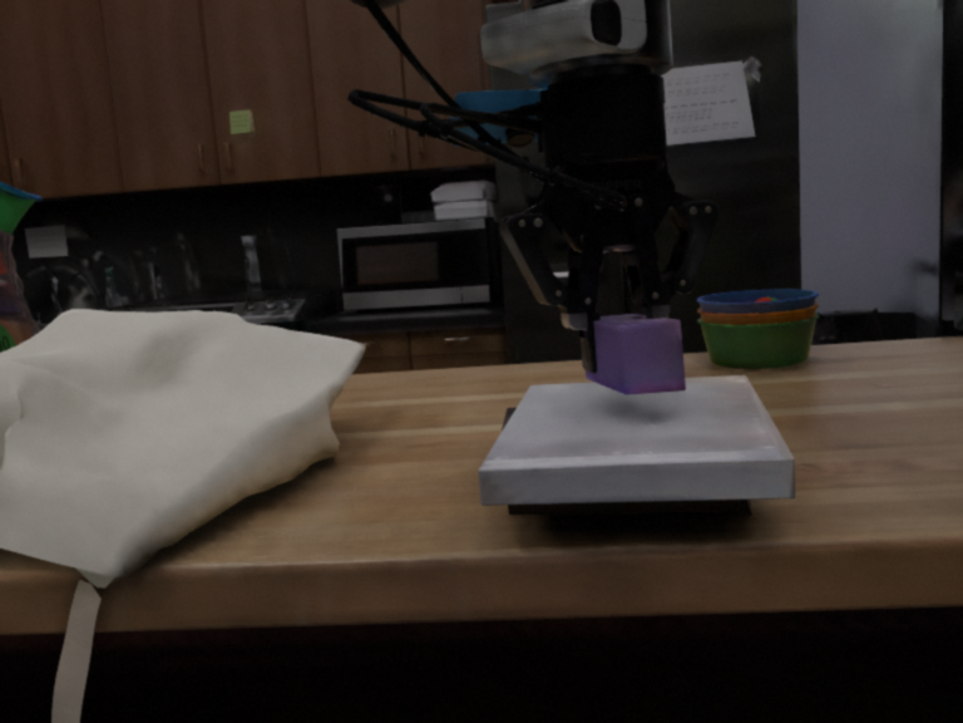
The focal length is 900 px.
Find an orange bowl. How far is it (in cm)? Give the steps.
Location: (780, 318)
Opposite edges: (701, 317), (814, 312)
Apparent size = sqrt((814 - 701)^2 + (317 - 312)^2) = 113 px
Real size ≈ 11.0 cm
Depth = focal length * real size / apparent size = 900 * 11.0 / 113 = 87.6 cm
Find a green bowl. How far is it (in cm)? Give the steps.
Location: (759, 347)
Opposite edges: (705, 344), (812, 339)
Apparent size = sqrt((812 - 705)^2 + (344 - 339)^2) = 107 px
Real size ≈ 10.4 cm
Depth = focal length * real size / apparent size = 900 * 10.4 / 107 = 87.5 cm
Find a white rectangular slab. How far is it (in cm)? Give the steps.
Location: (735, 448)
Opposite edges: (494, 443), (781, 436)
Apparent size = sqrt((781 - 494)^2 + (443 - 436)^2) = 287 px
Real size ≈ 15.0 cm
Depth = focal length * real size / apparent size = 900 * 15.0 / 287 = 47.0 cm
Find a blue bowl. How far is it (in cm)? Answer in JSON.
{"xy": [729, 299], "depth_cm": 98.5}
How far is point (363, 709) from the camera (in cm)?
50.6
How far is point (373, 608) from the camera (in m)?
0.480
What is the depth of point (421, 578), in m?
0.474
